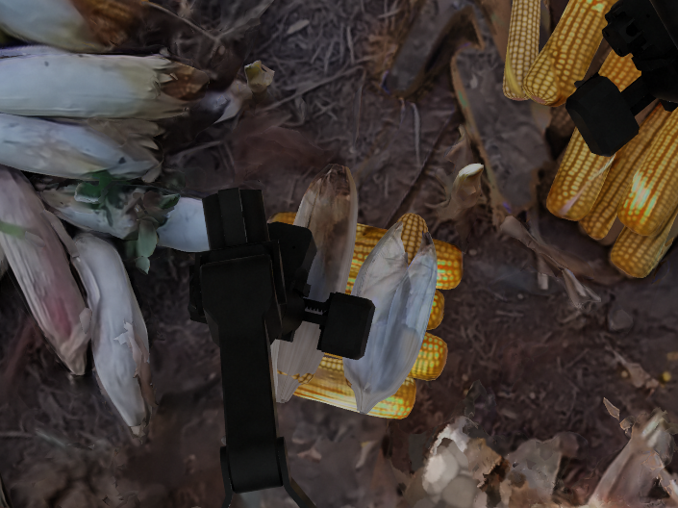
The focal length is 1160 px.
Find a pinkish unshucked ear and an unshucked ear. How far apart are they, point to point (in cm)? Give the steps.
Pinkish unshucked ear: at (11, 200), depth ≈ 125.4 cm
Unshucked ear: at (1, 86), depth ≈ 122.7 cm
Offset across the image ≈ 11.9 cm
Depth offset = 125.4 - 122.7 = 2.7 cm
Straight-line distance = √(offset across the image² + depth offset²) = √(11.9² + 2.7²) = 12.2 cm
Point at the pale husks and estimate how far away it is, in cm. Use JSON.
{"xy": [440, 486], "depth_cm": 130.8}
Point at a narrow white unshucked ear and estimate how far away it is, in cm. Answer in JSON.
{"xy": [108, 267], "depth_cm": 128.9}
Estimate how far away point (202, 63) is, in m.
1.294
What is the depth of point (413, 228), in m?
1.253
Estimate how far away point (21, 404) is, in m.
1.309
